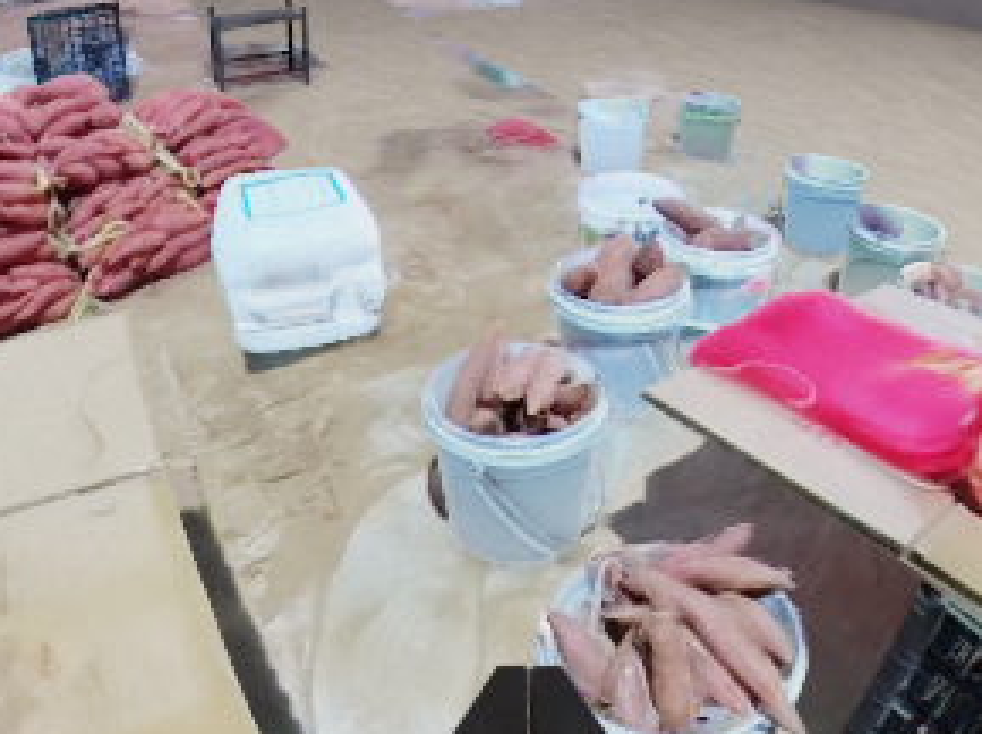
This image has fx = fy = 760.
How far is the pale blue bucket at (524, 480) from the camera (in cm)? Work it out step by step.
True size ≈ 17.3 cm
Opposite edges: (438, 452), (594, 462)
Apparent size = √((594 - 438)² + (462 - 452)²) = 156 px
Distance = focal length · true size / apparent size = 760 · 17.3 / 156 = 84.3 cm
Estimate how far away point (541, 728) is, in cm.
7.2
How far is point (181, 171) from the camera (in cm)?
162.5
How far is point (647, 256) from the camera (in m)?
1.13
